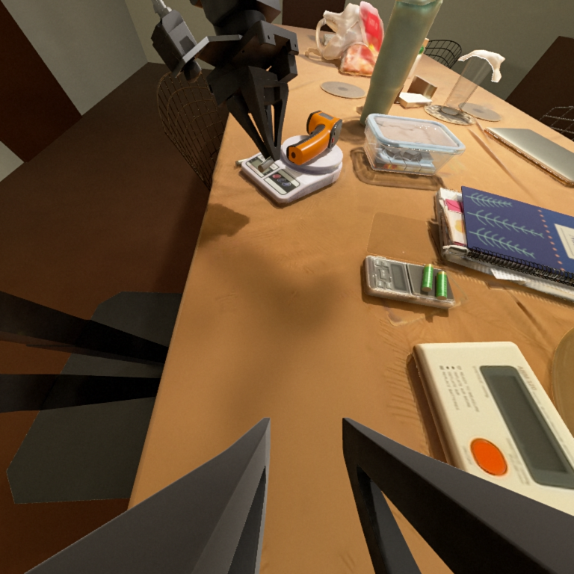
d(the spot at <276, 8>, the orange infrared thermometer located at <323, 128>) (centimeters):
17.5
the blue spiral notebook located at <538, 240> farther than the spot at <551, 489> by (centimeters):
15.5
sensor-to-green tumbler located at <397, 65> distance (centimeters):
41.7
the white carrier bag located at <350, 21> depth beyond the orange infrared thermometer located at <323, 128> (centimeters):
42.1
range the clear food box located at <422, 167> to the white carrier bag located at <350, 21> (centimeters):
94.7
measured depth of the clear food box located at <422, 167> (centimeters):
39.6
